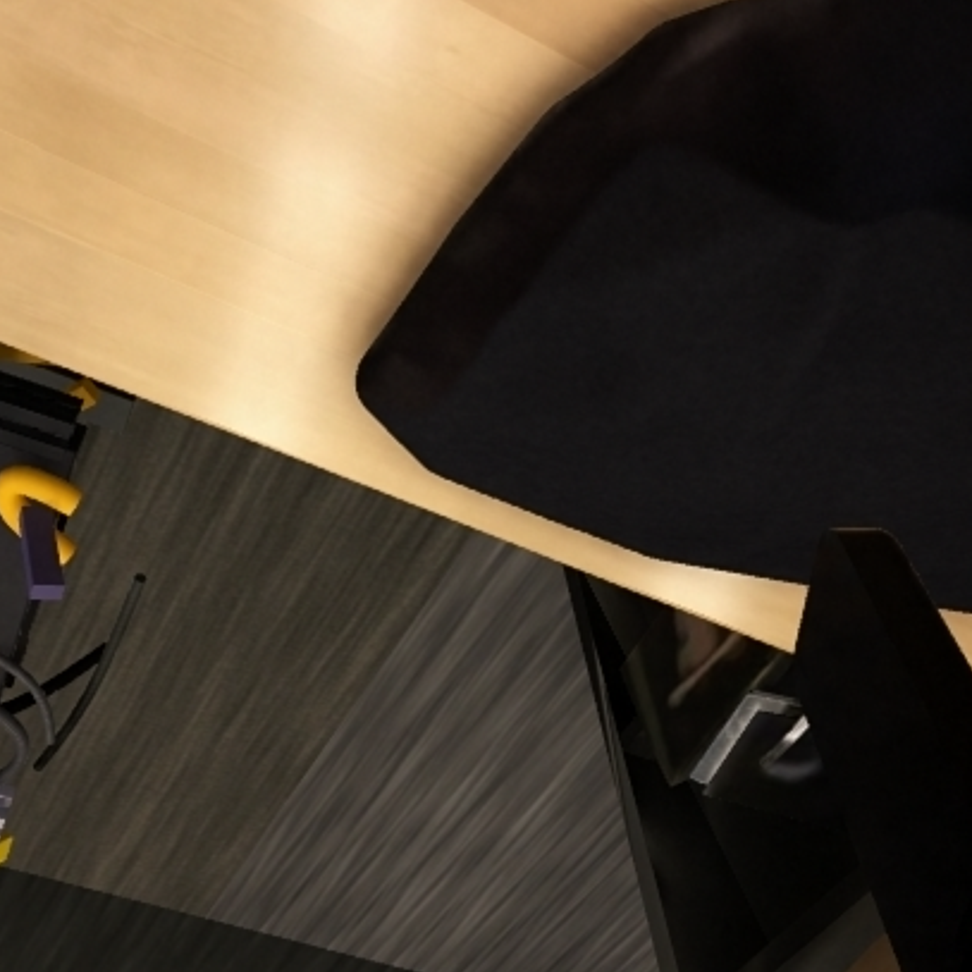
> Relative to the TCP, is the spot at pixel x=944, y=598 off to the right? True or false?
true
> How much farther forward along the gripper's pointing direction is the spot at pixel x=944, y=598 than the fingertips, in cm? No need to be exact.
Estimated 26 centimeters.
